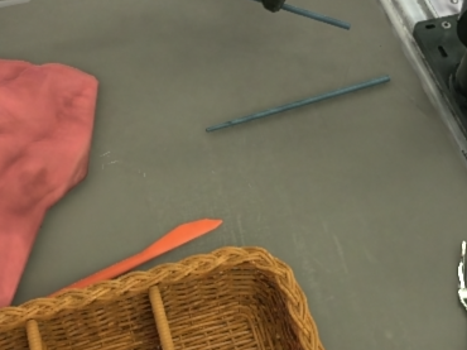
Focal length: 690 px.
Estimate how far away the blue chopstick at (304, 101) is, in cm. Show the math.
Actual size ≈ 19.5 cm
Edge pixels: (205, 130), (389, 77)
Apparent size = √((389 − 205)² + (130 − 77)²) = 191 px
Depth = focal length × actual size ÷ apparent size = 690 × 19.5 ÷ 191 = 70.4 cm
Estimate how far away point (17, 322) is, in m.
0.49
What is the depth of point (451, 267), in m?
0.59
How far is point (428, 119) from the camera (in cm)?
67.4
